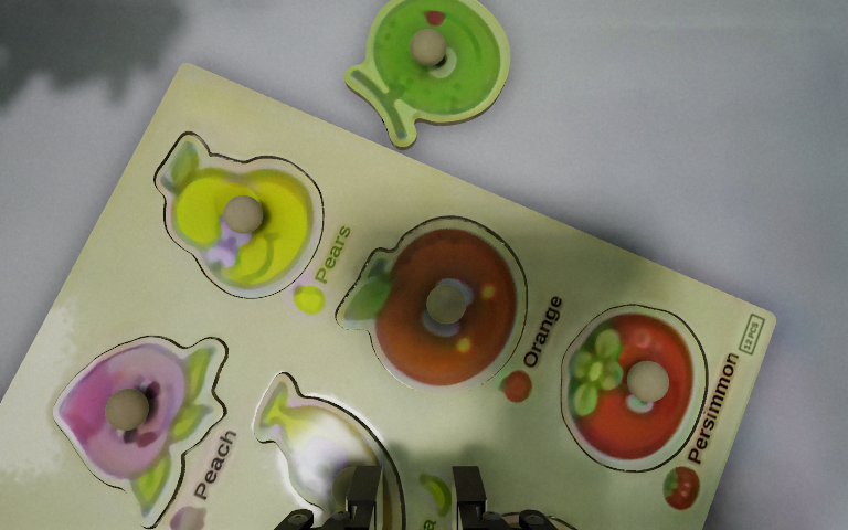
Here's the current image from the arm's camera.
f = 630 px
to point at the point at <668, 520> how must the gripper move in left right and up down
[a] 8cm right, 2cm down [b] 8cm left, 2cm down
a
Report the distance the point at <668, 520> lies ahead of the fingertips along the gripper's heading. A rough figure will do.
2cm
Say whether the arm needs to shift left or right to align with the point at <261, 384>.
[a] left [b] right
a
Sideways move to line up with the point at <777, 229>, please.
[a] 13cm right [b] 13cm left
a
